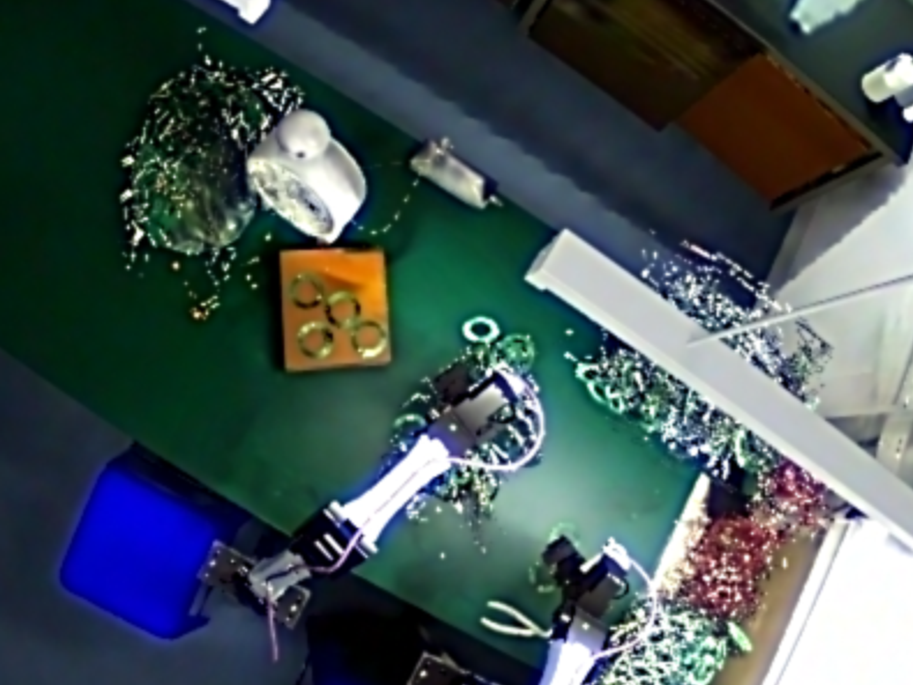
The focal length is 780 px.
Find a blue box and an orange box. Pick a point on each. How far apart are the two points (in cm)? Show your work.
Blue box: at (125, 538), depth ~ 149.6 cm
Orange box: at (366, 274), depth ~ 142.7 cm
Difference in the image plane ~ 78.7 cm
Depth difference = 149.6 - 142.7 = 6.9 cm
Total distance = sqrt(difference in the image plane**2 + depth difference**2) = sqrt(78.7**2 + 6.9**2) = 79.0 cm
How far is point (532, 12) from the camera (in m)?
2.30
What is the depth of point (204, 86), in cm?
135.0
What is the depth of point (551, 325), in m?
1.62
